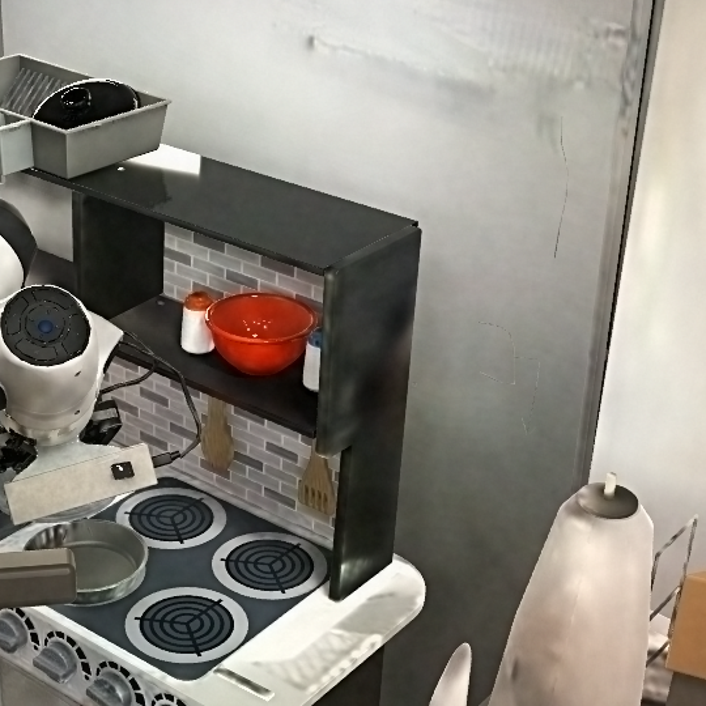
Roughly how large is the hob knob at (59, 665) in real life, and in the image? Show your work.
Actual span ≈ 4.0 cm
Endpoints: (43, 649), (71, 677)
Span in pixels = √((71 - 43)² + (677 - 649)²) = 40 px
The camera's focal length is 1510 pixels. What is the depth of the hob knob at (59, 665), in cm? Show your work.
Depth = focal length · actual span / span in pixels = 1510 · 4.0 / 40 = 151.0 cm
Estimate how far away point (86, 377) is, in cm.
122.8
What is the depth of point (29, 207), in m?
1.713
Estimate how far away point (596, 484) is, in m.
0.932
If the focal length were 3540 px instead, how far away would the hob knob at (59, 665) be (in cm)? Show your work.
Depth = focal length · actual span / span in pixels = 3540 · 4.0 / 40 = 354.0 cm
